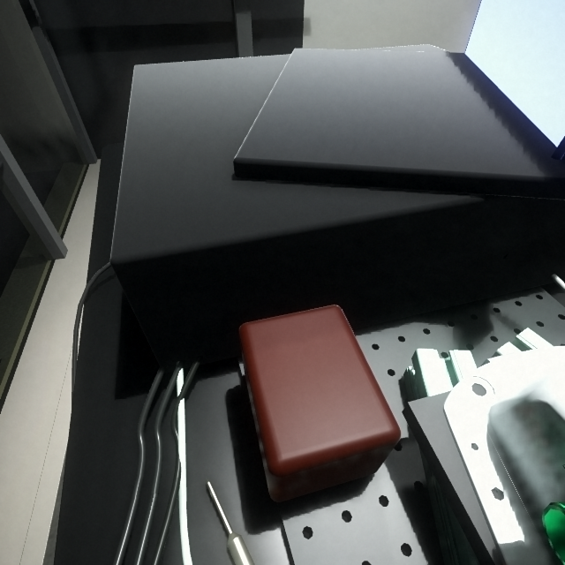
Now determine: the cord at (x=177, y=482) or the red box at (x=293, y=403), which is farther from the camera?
the cord
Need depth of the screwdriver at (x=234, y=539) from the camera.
20.0 centimetres
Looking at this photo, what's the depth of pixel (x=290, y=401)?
18.8 centimetres
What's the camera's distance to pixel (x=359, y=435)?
17.5 centimetres
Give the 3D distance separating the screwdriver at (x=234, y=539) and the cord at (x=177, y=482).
5.1 centimetres
